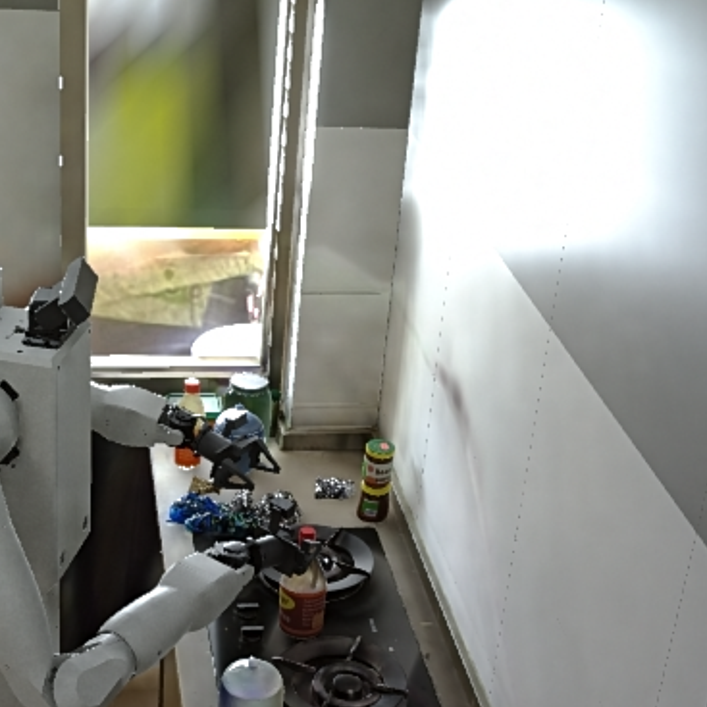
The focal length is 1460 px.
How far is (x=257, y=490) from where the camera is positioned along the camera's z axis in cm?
334.2

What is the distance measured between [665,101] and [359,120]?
54.50 inches

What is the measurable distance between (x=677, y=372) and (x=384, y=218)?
154.3 centimetres

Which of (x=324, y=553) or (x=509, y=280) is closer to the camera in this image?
(x=509, y=280)

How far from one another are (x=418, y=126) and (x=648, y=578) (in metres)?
1.468

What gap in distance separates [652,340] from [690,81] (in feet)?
1.106

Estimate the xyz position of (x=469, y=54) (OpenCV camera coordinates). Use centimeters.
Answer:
(21.8, -56.3, 278.1)

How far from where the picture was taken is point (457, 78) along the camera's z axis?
2.859 meters

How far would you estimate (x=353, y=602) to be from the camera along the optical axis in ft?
9.718

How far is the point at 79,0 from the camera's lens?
3.089 metres

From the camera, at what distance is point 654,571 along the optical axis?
6.316 ft

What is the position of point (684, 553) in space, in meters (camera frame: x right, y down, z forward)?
(0.416, 0.252, 1.832)

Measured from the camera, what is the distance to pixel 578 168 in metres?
2.206

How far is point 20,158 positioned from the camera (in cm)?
323.2

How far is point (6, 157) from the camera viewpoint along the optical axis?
3.225 m

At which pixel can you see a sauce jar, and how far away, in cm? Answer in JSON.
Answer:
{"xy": [372, 472], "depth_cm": 320.1}

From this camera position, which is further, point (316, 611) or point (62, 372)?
point (316, 611)

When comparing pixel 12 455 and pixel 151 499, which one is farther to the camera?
pixel 151 499
